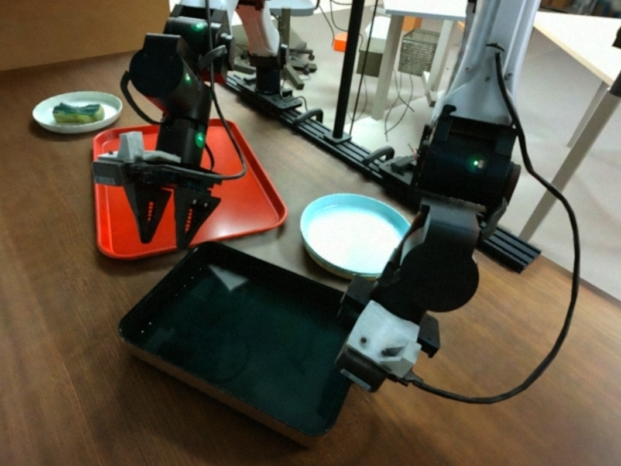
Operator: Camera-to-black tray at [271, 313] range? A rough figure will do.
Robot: 0.53 m.
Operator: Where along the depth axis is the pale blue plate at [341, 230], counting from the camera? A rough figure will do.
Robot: 0.67 m.
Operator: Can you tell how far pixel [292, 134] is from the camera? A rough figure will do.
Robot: 0.93 m.
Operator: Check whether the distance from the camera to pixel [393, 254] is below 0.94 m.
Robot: Yes.
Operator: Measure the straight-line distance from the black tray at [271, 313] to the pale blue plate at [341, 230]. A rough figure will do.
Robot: 0.20 m.
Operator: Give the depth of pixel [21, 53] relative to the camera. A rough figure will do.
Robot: 1.07 m.
